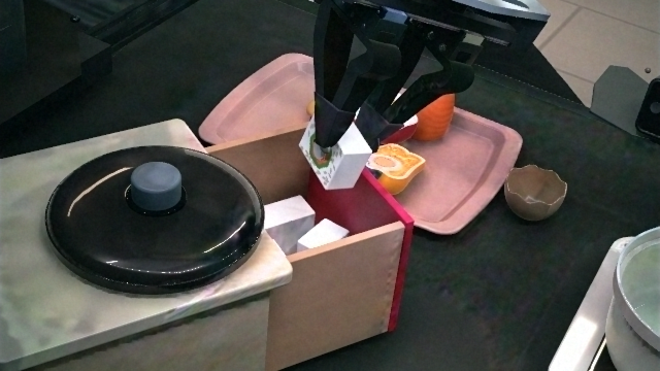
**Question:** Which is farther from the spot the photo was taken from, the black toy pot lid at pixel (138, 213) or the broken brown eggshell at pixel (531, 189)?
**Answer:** The broken brown eggshell.

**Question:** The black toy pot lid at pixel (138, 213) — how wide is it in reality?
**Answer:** 112 millimeters.

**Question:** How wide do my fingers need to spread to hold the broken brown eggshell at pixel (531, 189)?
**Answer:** 42 millimeters.

